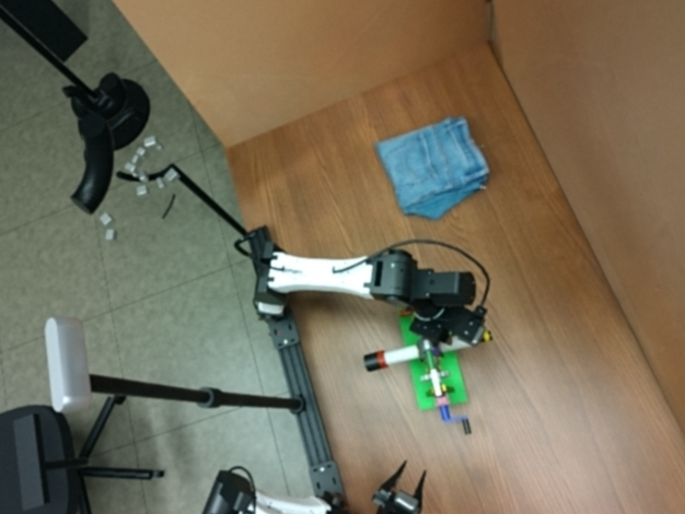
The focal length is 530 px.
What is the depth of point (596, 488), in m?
1.14
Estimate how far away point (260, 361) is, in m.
2.17
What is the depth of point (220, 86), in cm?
135.3
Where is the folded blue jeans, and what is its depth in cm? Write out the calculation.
Position in the image: (438, 150)
Endpoints: (392, 186), (480, 149)
Size in the image = √((480 − 392)² + (186 − 149)²) = 95 px
True size ≈ 23.3 cm
Distance = focal length × true size / size in the image = 530 × 23.3 / 95 = 130.0 cm
